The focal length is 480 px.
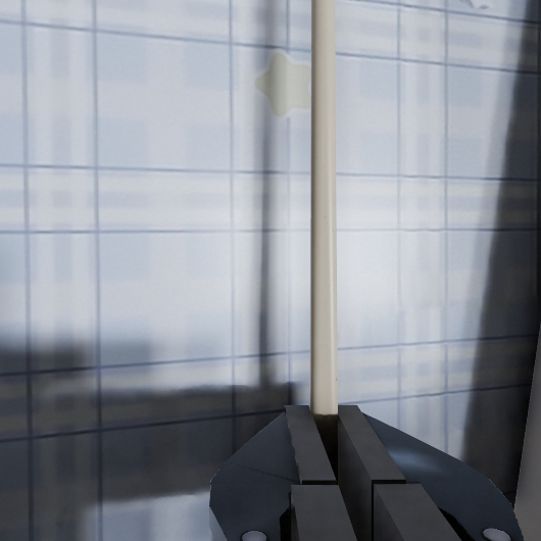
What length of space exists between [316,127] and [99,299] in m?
0.070

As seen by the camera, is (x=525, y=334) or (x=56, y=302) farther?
(x=525, y=334)

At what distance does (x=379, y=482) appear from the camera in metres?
0.087

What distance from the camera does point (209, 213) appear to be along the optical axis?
0.128 m

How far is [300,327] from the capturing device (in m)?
0.139

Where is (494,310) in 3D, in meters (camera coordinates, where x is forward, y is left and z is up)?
(0.159, -0.072, -0.013)

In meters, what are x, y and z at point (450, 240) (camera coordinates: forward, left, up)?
(0.152, -0.056, 0.010)

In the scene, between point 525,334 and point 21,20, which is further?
point 525,334

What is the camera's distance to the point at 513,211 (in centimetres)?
15.9

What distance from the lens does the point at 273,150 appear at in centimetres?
13.2

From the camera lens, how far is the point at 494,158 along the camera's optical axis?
0.155m

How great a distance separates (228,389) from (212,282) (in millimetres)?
30

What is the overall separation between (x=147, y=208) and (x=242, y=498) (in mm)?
73

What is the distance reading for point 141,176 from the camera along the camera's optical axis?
12.2 cm

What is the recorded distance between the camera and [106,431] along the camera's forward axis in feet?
0.409

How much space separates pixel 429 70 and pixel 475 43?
0.019 m

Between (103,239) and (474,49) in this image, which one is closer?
(103,239)
